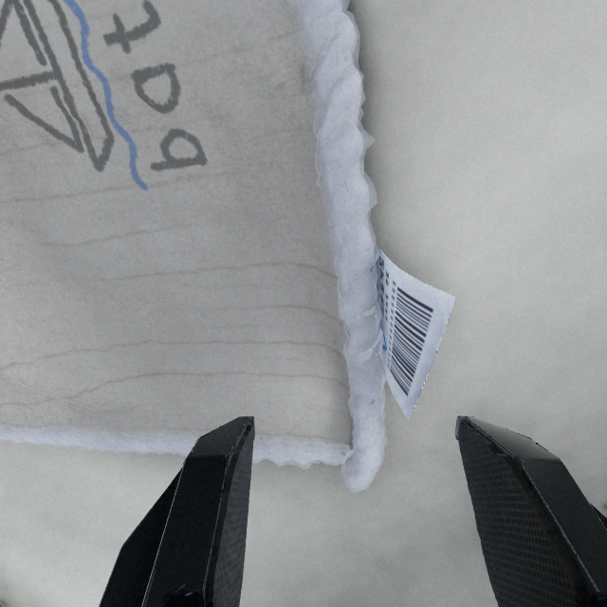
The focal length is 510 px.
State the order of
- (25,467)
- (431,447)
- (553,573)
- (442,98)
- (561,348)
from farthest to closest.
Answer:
(25,467) > (431,447) > (561,348) > (442,98) > (553,573)

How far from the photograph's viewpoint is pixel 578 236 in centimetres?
10.8

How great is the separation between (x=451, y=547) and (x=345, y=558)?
4.4 centimetres

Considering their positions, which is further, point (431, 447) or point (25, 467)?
point (25, 467)

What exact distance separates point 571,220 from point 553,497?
58 millimetres

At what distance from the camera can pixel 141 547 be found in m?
0.078

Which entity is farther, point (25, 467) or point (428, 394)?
point (25, 467)

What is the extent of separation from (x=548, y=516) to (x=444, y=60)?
81 mm

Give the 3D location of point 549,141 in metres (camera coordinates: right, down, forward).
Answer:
(0.048, -0.031, 0.100)

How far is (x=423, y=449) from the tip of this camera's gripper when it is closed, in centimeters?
4.8

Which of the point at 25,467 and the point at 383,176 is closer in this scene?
the point at 383,176

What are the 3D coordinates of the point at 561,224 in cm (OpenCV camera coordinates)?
(5.4, -1.7, 10.8)

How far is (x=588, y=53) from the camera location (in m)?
0.091

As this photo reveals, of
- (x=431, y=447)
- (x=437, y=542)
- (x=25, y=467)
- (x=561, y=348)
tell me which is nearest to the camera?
(x=561, y=348)

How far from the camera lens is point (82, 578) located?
289 millimetres

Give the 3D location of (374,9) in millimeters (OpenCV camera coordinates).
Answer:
(13, -55, 97)

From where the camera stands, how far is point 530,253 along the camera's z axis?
11.3cm

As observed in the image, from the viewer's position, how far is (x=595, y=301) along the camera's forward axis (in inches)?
4.52

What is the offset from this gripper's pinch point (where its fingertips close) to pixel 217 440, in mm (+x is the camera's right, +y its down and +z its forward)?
(-28, -2, -21)

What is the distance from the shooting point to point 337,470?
173 mm

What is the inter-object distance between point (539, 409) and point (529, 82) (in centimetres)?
8.2

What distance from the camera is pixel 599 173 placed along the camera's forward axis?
0.100 meters

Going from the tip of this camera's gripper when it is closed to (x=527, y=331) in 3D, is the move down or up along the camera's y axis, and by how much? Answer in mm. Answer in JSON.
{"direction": "up", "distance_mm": 21}

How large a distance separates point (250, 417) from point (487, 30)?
0.091 meters

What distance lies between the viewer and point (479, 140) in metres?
0.104

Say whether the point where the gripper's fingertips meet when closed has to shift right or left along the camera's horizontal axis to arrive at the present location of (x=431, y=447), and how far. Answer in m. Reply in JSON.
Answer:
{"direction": "right", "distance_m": 0.026}

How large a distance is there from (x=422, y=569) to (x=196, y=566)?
0.489ft
